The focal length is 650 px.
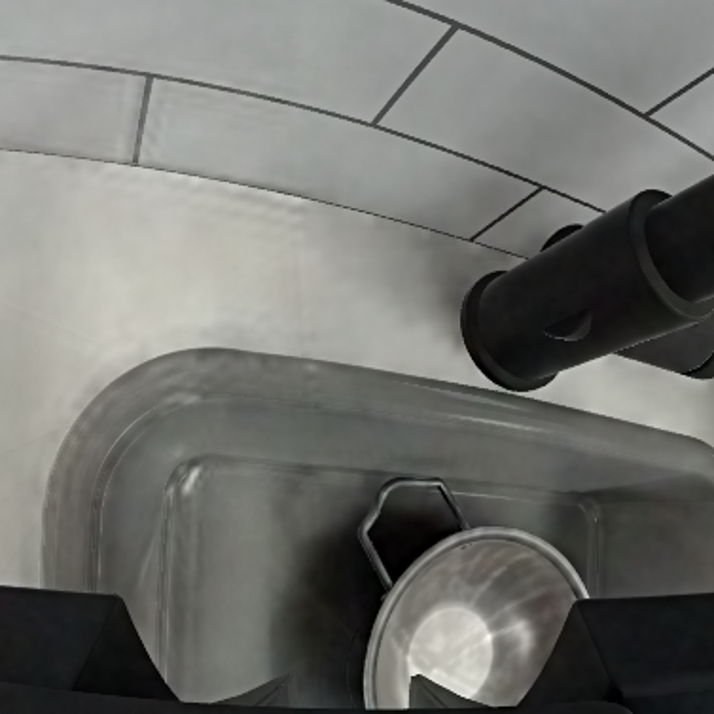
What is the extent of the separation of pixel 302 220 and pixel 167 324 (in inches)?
1.86

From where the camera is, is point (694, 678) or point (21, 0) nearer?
point (694, 678)

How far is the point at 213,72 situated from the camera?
0.126 metres

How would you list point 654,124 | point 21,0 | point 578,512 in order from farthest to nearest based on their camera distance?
point 578,512 > point 654,124 > point 21,0

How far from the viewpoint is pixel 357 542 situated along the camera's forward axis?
0.220 metres

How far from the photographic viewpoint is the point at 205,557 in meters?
0.198

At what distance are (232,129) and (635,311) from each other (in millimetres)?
100

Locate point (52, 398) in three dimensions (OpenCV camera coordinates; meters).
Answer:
(-0.069, 0.007, 0.135)

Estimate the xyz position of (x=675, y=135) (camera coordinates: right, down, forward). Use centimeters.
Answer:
(7.2, -5.4, 13.2)

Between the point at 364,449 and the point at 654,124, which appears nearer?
the point at 654,124

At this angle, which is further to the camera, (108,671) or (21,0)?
(21,0)

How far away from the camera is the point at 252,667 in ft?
0.633

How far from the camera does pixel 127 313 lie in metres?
0.147

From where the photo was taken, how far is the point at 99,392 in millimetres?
137

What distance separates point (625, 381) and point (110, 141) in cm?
17.2

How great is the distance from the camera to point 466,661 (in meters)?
0.222

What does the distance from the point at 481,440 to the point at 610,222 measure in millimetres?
74

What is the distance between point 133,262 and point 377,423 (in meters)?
0.074

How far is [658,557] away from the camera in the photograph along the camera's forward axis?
0.236m

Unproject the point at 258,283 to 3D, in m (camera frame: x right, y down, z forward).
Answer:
(-0.025, -0.019, 0.162)

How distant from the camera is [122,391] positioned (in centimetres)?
13.6

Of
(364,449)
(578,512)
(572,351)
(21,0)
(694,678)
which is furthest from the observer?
(578,512)

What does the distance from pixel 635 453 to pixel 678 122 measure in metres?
0.108
